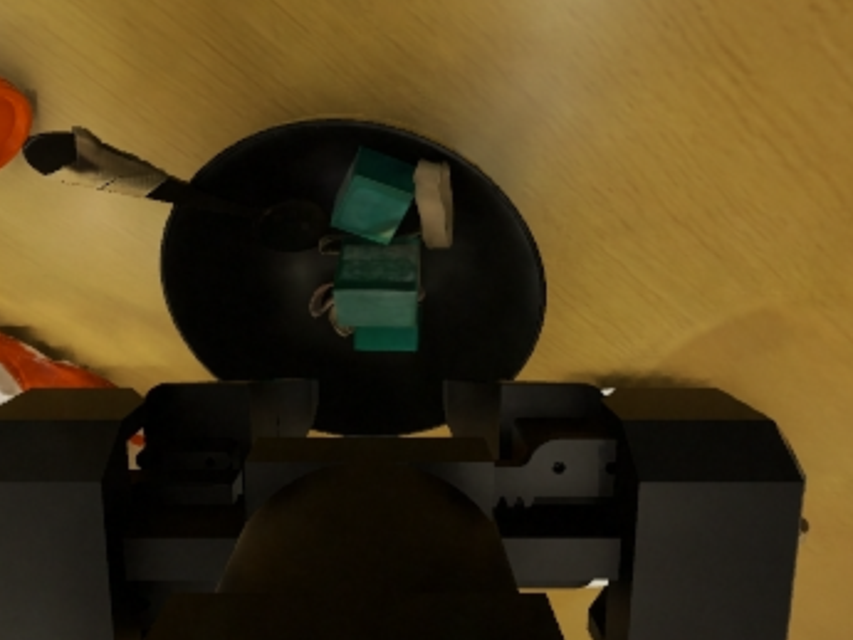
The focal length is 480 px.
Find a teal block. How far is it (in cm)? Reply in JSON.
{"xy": [359, 201], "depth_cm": 22.5}
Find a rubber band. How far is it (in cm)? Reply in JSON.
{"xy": [438, 211], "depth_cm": 23.4}
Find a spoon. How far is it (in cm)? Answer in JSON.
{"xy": [275, 226], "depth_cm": 24.5}
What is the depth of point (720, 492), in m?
0.10
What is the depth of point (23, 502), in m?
0.10
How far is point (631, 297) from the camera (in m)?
0.28
